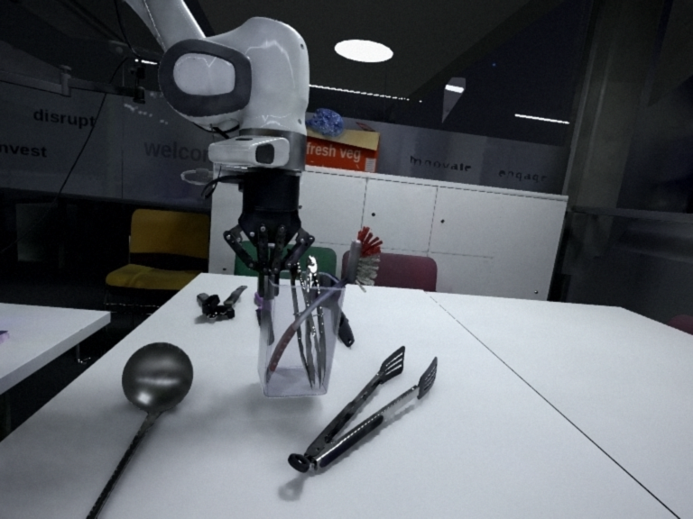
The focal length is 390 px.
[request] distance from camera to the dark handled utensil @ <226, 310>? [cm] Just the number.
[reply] 86.9
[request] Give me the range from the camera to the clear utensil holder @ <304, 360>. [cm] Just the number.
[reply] 53.8
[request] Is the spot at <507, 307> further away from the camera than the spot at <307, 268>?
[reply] yes
